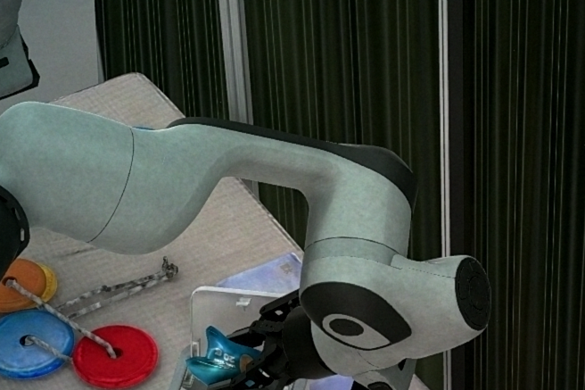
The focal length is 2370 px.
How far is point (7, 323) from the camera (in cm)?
278.3
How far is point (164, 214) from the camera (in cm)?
205.4
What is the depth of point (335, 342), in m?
2.260
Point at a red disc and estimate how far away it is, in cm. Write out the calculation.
Location: (95, 355)
Endpoints: (72, 356), (157, 356)
Span in pixels = 157 - 72 = 85 px
Physical span ≈ 9.9 cm
Distance = focal length × physical span / span in pixels = 2370 × 9.9 / 85 = 276.0 cm
